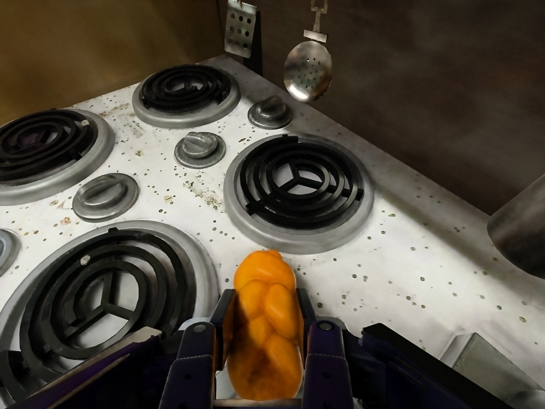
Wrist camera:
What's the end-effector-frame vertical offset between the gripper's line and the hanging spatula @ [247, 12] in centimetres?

23.0 up

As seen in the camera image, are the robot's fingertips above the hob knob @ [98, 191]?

no

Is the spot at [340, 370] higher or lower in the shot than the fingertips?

lower

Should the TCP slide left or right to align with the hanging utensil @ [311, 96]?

right

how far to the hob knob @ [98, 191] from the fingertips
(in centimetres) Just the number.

17.2

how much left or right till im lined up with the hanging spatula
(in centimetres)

2.0 left

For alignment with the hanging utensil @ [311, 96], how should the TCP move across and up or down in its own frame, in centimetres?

3.6 right / 14.6 up

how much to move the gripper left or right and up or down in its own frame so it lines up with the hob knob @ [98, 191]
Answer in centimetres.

14.3 left / 6.6 up

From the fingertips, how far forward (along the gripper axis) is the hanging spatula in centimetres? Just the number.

9.5

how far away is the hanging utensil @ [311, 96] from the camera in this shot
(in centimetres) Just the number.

20.2

